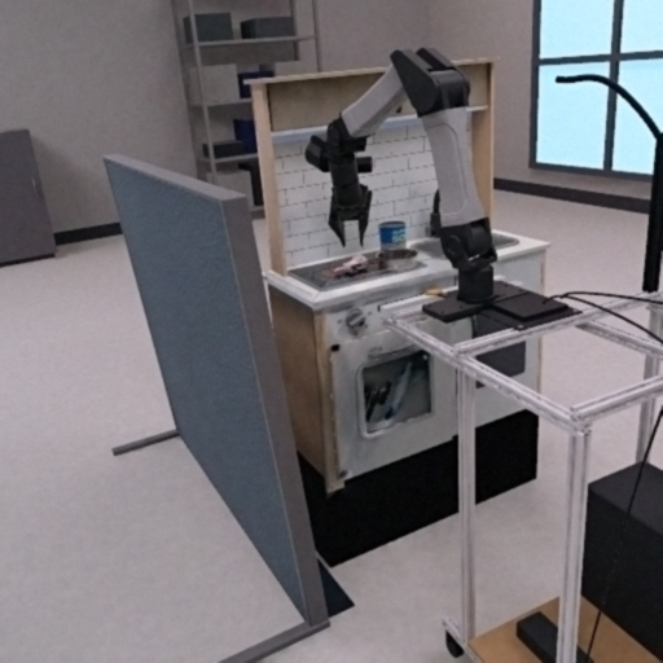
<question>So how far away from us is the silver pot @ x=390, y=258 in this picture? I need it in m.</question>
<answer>1.59m</answer>
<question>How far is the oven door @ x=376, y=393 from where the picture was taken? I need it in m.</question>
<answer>1.53m</answer>
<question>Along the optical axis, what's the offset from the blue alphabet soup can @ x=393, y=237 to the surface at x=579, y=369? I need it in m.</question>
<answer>0.93m</answer>
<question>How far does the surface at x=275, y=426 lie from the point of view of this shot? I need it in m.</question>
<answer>1.24m</answer>
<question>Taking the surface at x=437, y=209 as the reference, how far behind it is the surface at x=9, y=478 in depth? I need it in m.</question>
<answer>0.37m</answer>
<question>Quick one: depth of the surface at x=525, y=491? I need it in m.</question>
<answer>1.85m</answer>
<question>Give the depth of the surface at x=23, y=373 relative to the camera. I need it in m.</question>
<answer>2.91m</answer>
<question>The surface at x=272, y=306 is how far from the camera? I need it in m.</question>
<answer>1.63m</answer>
